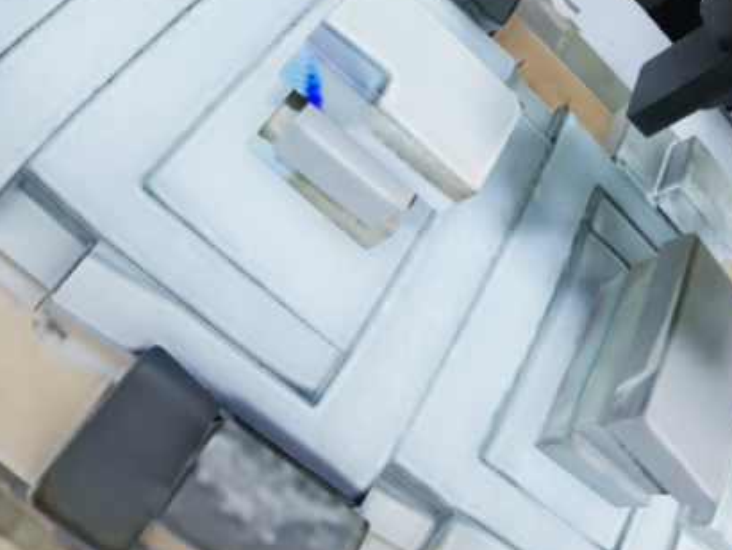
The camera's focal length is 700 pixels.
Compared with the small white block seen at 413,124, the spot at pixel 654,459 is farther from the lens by 0.033 m.
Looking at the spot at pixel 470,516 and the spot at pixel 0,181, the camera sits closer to the spot at pixel 0,181.
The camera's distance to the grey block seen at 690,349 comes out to 0.219 m.
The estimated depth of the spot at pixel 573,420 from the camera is 0.232 m.
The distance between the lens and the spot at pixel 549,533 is 0.237 m.
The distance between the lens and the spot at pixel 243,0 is 0.230 m.
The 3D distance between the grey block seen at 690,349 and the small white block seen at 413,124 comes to 0.124 m.
